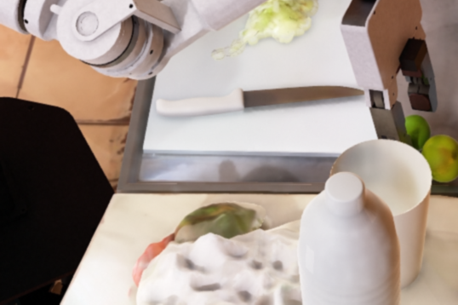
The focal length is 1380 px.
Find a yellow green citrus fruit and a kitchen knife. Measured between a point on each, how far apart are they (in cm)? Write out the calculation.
Yellow green citrus fruit: at (446, 161), depth ≈ 192.1 cm
Kitchen knife: at (268, 98), depth ≈ 208.7 cm
Gap in the image plane ≈ 26.4 cm
Depth gap = 208.7 - 192.1 = 16.6 cm
Distance = √(gap in the image plane² + depth gap²) = √(26.4² + 16.6²) = 31.2 cm
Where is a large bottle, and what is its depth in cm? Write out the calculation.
Location: (360, 249)
Opposite edges: (299, 238), (398, 238)
Span in the image = 398 - 299 = 99 px
True span ≈ 11.4 cm
Distance = focal length × true span / span in the image = 1380 × 11.4 / 99 = 158.9 cm
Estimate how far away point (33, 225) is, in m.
2.73
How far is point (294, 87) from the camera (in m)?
2.10
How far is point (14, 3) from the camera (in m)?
1.68
